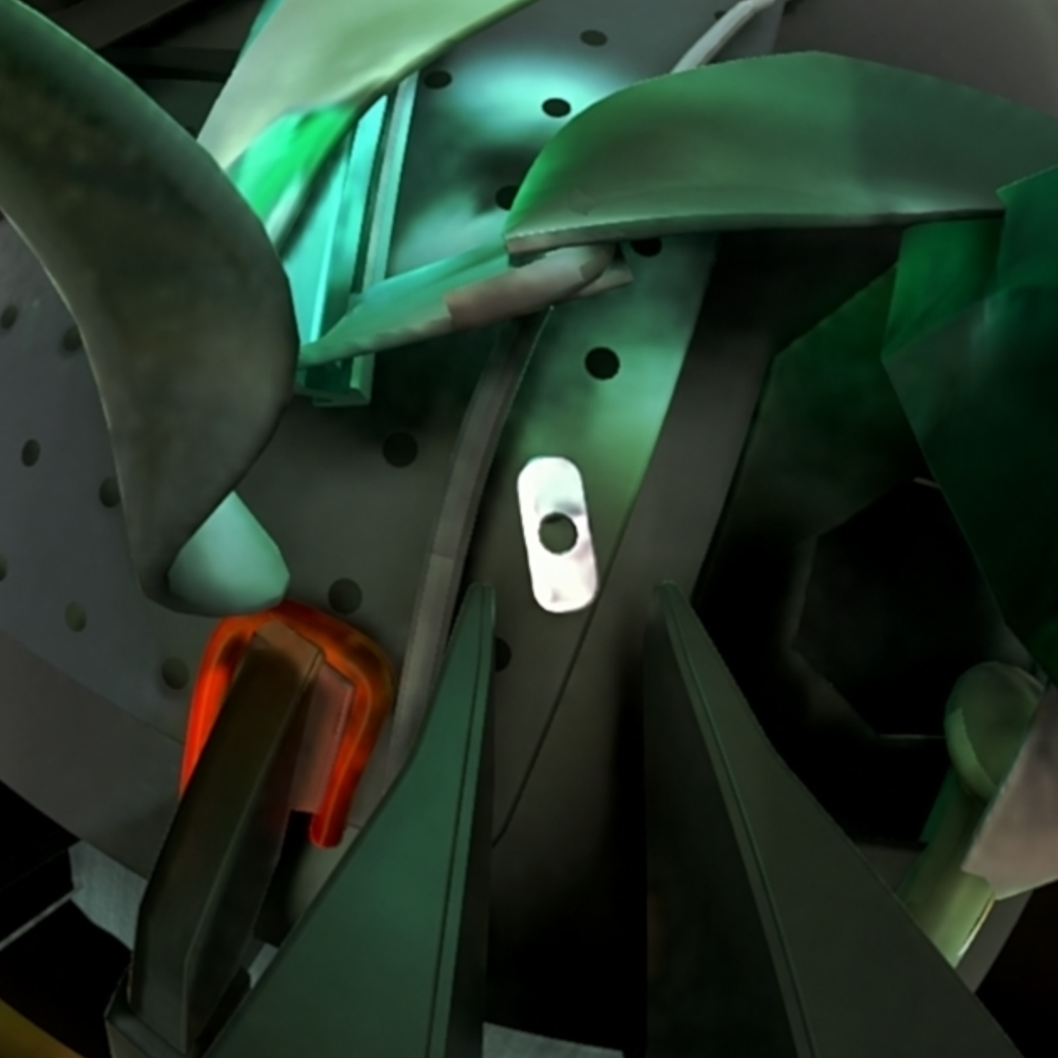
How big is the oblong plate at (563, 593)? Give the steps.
Physical span ≈ 2.4 cm
Edges: (546, 455), (569, 613)
Span in pixels = sqrt((569 - 546)^2 + (613 - 455)^2) = 160 px
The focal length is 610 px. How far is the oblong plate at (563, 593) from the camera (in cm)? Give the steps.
Distance from the camera = focal length * physical span / span in pixels = 610 * 2.4 / 160 = 9.2 cm
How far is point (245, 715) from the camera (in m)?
0.079
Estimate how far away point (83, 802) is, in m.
0.106
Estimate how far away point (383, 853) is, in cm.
4.6
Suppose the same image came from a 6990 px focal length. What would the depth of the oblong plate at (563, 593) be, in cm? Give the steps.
Distance from the camera = focal length * physical span / span in pixels = 6990 * 2.4 / 160 = 104.8 cm
